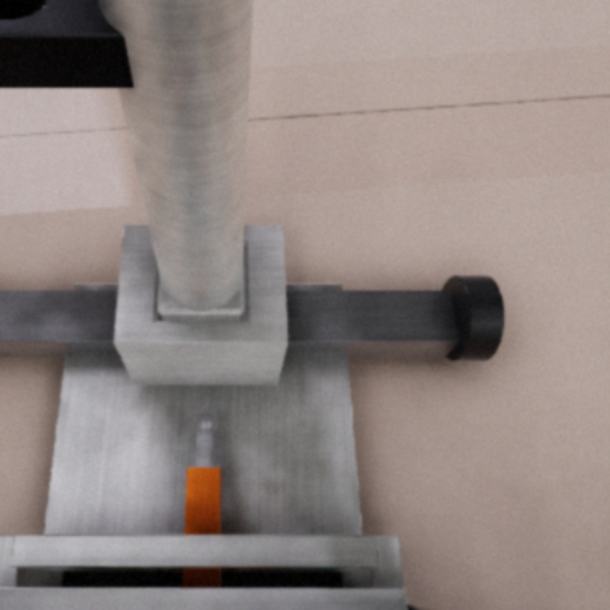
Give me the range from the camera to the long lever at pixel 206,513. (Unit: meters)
0.123
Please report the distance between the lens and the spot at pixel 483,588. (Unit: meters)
0.148
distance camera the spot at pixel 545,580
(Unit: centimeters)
15.1
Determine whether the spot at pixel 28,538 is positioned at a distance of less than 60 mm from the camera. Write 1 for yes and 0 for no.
0
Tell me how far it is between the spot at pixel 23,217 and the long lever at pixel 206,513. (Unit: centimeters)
11.9
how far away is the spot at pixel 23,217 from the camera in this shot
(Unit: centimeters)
18.0
